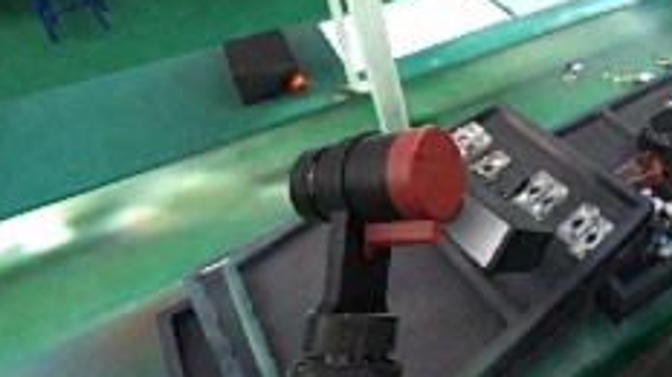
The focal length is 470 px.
In this picture, how far from the camera is the surface at (406, 15)? Answer in cm. Round it.
about 116 cm
In this picture, how far from the camera is the black box located at (276, 65)? Answer in cm. Round it.
about 97 cm
In this picture, how far from the camera is the surface at (580, 59)? Answer in cm. Round it.
about 91 cm
In this picture, how far from the camera is the surface at (111, 274)? Answer in cm. Round it.
about 82 cm
In this picture, how far from the camera is the surface at (320, 334)? Answer in cm. Round it.
about 27 cm
